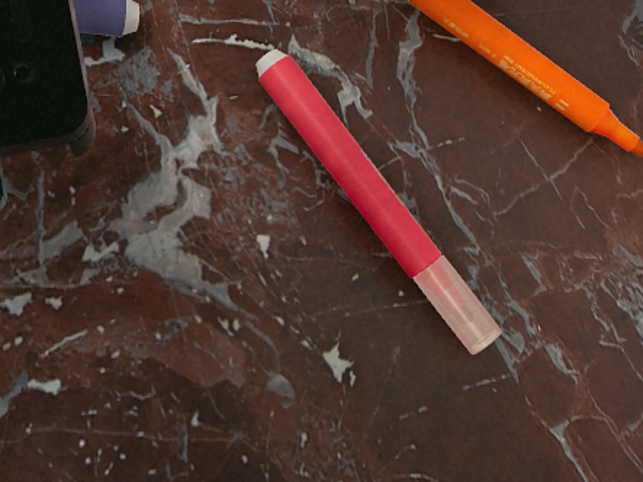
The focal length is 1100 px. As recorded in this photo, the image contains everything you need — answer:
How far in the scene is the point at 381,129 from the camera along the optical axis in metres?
0.427

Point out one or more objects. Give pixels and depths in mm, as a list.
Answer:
- translucent pen cap (452, 305): 399 mm
- red pen (391, 221): 400 mm

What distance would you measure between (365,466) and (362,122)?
13.1 centimetres

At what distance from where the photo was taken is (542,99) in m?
0.459

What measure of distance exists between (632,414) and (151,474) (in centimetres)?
18.8

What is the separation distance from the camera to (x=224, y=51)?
0.413 metres

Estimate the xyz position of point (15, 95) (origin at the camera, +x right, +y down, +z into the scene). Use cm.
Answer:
(-5.6, -2.7, 20.4)

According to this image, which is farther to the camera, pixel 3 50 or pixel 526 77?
pixel 526 77

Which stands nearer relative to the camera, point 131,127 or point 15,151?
point 15,151

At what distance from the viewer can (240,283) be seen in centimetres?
38.8

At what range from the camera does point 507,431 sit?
0.406 meters

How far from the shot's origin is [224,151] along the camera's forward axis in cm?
40.1

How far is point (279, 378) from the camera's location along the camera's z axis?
0.382 meters

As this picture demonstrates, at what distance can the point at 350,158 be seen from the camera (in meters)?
0.401

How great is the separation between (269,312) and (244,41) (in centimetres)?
10.6

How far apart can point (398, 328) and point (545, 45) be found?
0.149 meters

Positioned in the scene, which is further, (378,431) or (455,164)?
(455,164)

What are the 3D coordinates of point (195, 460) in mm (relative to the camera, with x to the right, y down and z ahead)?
(-41, 72, 364)
